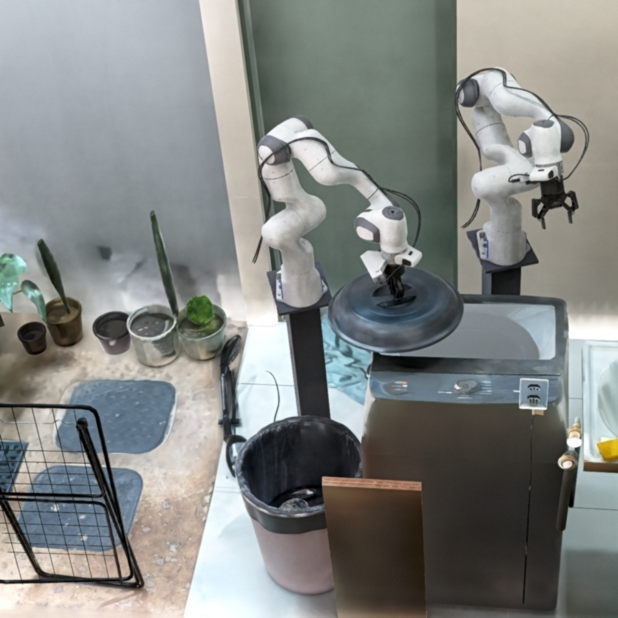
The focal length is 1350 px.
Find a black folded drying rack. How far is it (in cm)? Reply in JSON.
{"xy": [89, 442], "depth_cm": 439.4}
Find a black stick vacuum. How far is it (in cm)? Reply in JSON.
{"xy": [231, 348], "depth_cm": 600.7}
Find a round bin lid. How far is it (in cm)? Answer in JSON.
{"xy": [428, 318], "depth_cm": 438.4}
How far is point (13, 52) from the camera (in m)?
5.374
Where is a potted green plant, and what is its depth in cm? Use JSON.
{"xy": [200, 311], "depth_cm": 590.4}
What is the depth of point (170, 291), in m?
5.895
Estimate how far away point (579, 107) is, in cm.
513.7
